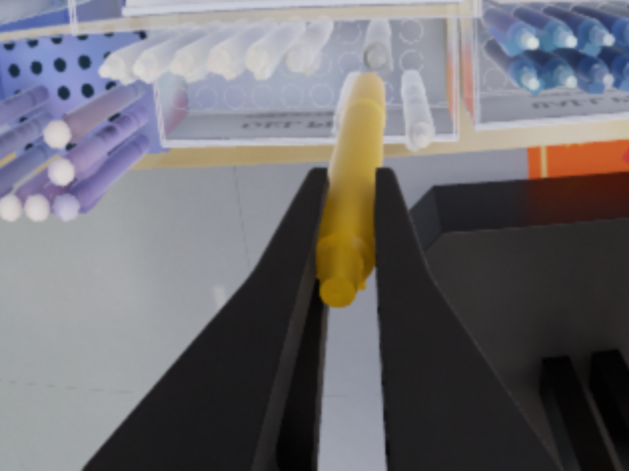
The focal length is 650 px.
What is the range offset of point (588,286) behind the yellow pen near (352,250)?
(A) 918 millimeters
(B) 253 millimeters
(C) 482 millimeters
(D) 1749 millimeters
A
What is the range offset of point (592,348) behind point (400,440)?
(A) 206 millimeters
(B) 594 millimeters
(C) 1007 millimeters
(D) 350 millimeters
C
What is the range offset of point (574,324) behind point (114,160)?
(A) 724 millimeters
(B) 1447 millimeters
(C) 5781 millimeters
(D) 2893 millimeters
A
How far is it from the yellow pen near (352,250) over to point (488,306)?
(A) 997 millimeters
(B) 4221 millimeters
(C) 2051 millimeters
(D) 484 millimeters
A
